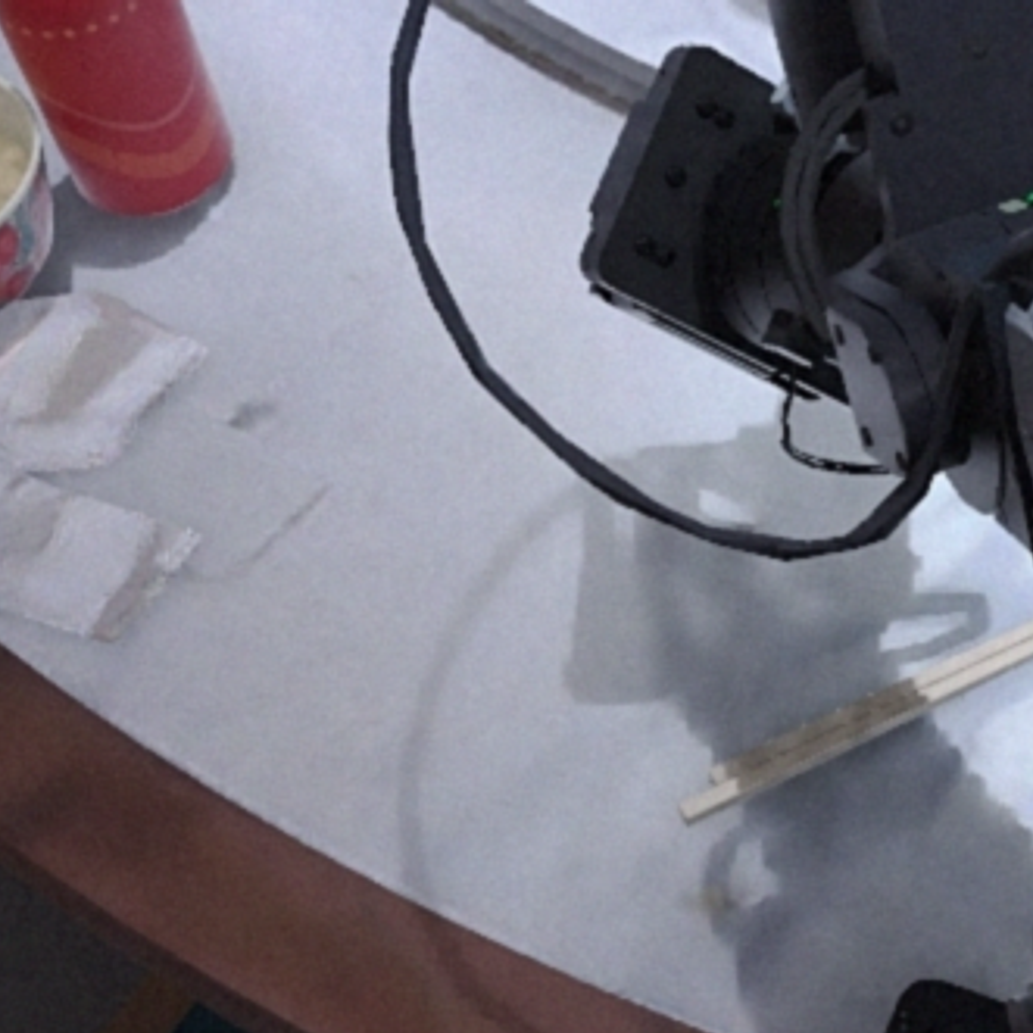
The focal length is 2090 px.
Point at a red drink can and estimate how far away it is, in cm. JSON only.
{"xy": [148, 160], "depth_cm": 79.0}
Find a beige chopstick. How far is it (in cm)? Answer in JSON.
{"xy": [940, 691], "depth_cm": 67.4}
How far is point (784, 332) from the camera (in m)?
0.508
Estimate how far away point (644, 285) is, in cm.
53.8
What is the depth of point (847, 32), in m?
0.438
